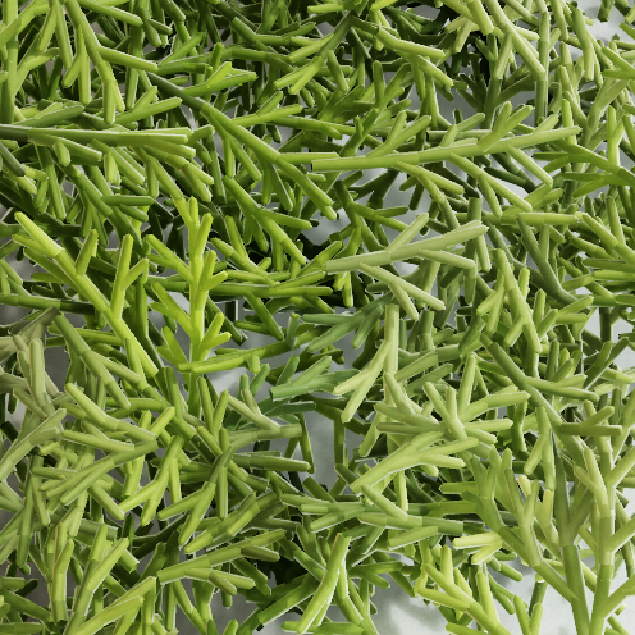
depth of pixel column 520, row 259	262 millimetres.
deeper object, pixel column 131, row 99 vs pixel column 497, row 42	Pixel column 497, row 42.
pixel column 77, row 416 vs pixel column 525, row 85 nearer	Pixel column 77, row 416.
